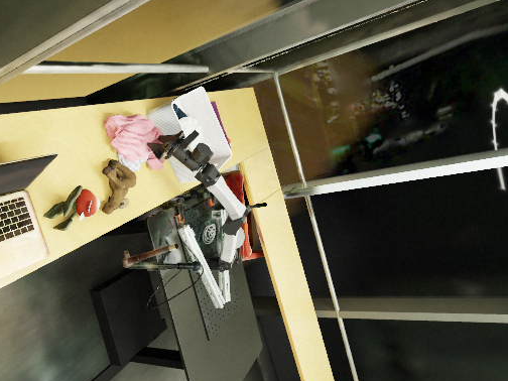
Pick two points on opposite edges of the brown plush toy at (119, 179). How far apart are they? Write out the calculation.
Physical size ≈ 17.2 cm
Endpoints: (119, 162), (119, 208)
Size in pixels = 208 - 162 = 46 px
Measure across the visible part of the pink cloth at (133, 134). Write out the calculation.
Physical size ≈ 18.0 cm
Endpoints: (133, 115), (133, 161)
Size in pixels = 161 - 115 = 46 px
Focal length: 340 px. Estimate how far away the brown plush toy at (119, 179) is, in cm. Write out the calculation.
Distance = focal length · physical size / size in pixels = 340 · 17.2 / 46 = 127.1 cm
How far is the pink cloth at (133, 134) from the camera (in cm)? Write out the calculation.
Distance = focal length · physical size / size in pixels = 340 · 18.0 / 46 = 133.0 cm
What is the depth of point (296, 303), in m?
2.500
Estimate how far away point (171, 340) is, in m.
2.377
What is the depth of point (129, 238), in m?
2.218
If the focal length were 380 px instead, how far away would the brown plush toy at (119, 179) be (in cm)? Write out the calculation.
Distance = focal length · physical size / size in pixels = 380 · 17.2 / 46 = 142.1 cm
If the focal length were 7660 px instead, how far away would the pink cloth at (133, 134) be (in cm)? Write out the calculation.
Distance = focal length · physical size / size in pixels = 7660 · 18.0 / 46 = 2997.4 cm
